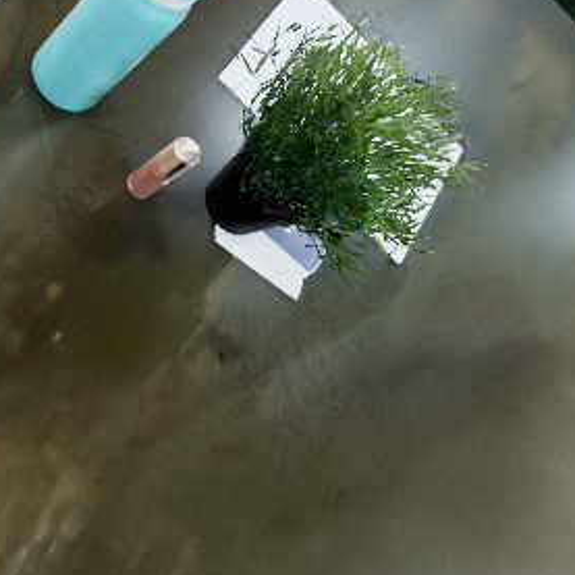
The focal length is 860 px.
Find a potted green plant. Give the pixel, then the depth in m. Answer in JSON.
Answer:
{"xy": [252, 187], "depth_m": 0.712}

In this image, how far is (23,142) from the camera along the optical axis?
68.9cm

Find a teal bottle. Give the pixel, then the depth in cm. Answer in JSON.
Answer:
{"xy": [77, 79], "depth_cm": 68.1}

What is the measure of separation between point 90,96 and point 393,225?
0.271m

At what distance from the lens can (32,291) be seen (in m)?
0.659

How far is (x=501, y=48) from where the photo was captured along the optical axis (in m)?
1.214

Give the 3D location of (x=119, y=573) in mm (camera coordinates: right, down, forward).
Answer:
(-125, 207, 648)

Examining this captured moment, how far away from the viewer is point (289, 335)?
82.0 cm

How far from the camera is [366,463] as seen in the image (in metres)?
0.835

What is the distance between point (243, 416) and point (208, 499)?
7.9 centimetres

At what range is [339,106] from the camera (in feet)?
2.329

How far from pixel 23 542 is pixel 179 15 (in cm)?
39.5

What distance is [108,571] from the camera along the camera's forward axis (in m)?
0.643

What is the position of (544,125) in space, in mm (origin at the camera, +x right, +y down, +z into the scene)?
(342, -223, 1221)

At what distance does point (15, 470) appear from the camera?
61.5 cm

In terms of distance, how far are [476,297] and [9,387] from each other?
1.855 feet
